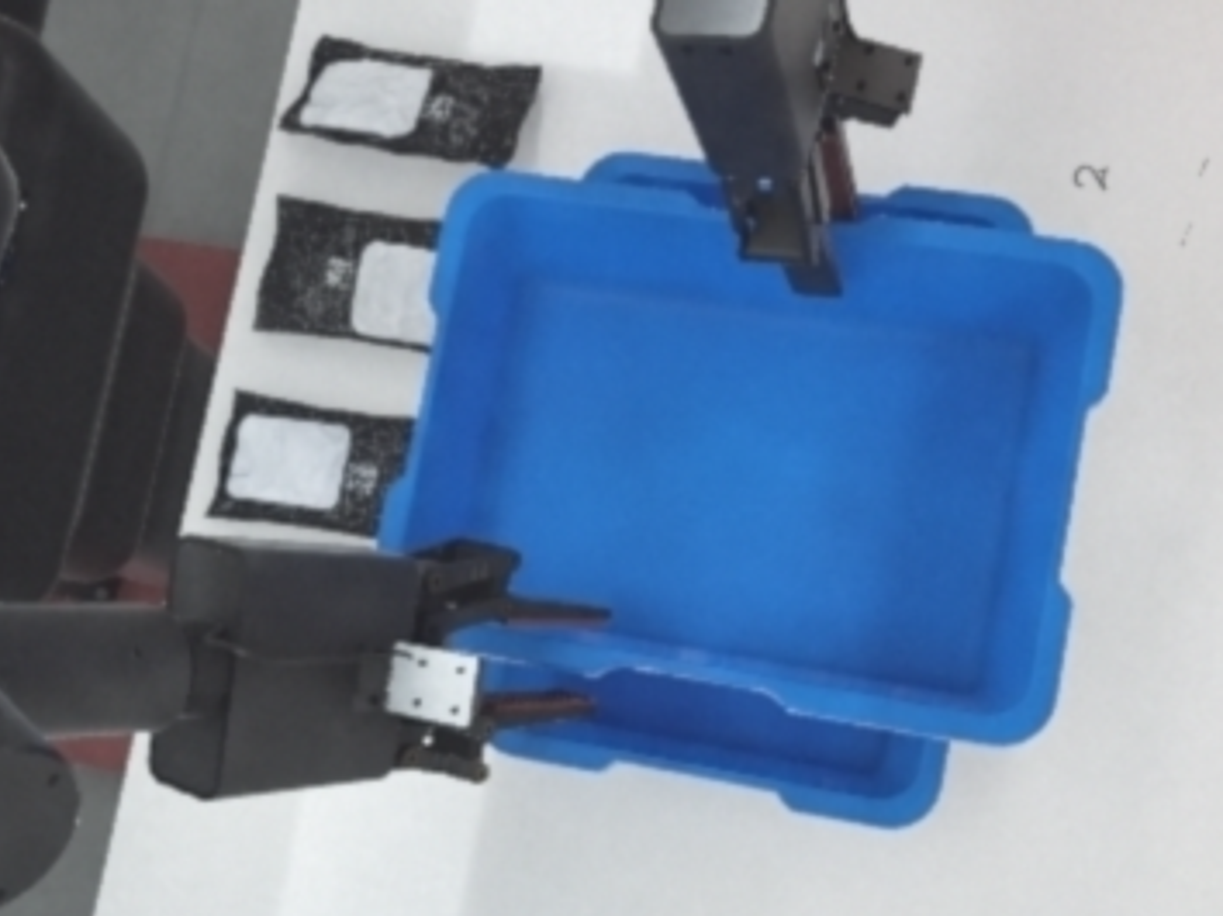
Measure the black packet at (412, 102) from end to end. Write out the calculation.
Actual size ≈ 13.0 cm
Edges: (304, 87), (524, 119)
Size in the image = sqrt((524 - 304)^2 + (119 - 87)^2) = 222 px
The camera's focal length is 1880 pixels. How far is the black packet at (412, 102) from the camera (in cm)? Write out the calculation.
Depth = focal length * actual size / size in the image = 1880 * 13.0 / 222 = 110.1 cm
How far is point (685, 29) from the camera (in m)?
0.661
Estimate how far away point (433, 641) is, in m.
0.776
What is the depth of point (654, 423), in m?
0.933
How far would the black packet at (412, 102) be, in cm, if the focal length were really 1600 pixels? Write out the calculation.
Depth = focal length * actual size / size in the image = 1600 * 13.0 / 222 = 93.7 cm
